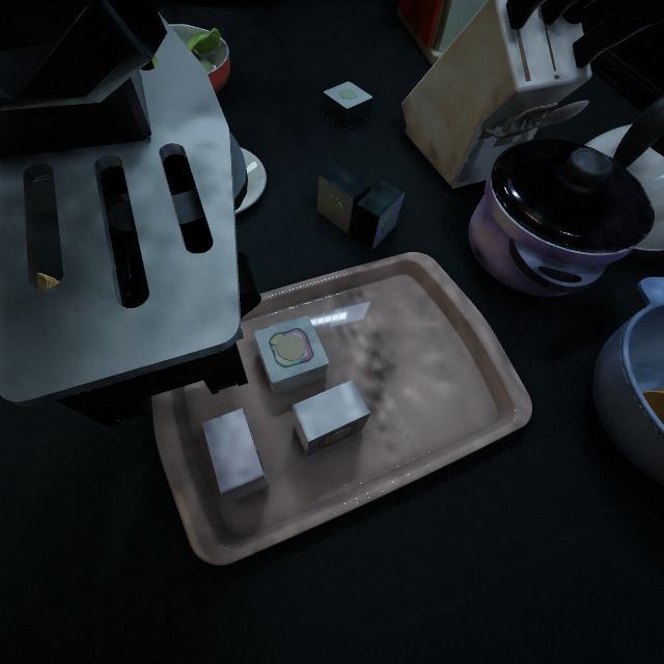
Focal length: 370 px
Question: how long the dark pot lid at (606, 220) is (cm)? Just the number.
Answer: 11.1

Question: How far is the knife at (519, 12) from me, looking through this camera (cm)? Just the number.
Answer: 23.9

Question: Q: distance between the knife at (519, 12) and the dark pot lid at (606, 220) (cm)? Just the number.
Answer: 14.5

